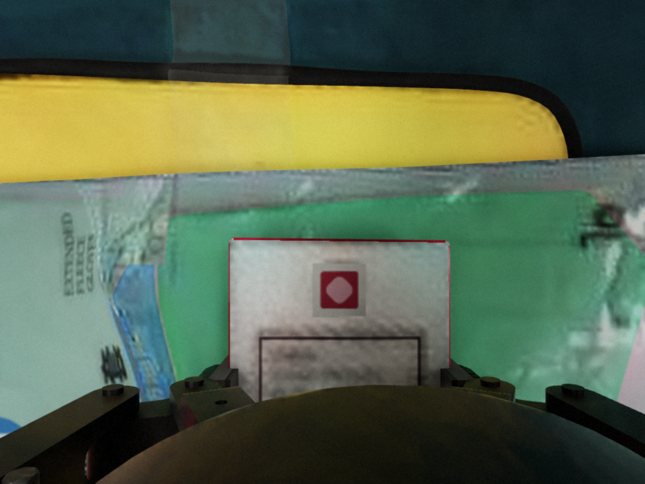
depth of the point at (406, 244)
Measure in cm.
13.6

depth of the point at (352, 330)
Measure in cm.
13.5

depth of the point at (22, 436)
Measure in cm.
8.5

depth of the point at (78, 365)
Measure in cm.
18.4

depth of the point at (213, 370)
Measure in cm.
14.7

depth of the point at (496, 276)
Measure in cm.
17.9

